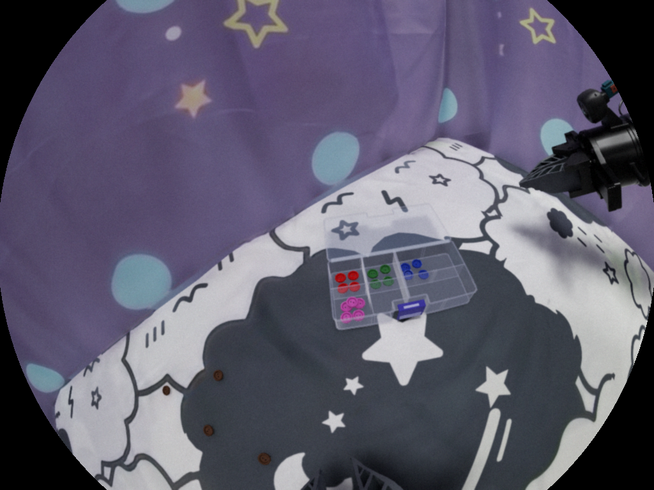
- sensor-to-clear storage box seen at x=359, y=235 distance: 23.9 cm
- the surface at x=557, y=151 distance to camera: 13.8 cm
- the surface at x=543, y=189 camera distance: 15.6 cm
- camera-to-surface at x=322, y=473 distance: 8.1 cm
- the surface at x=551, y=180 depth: 14.2 cm
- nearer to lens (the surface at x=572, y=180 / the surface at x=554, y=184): the surface at x=572, y=180
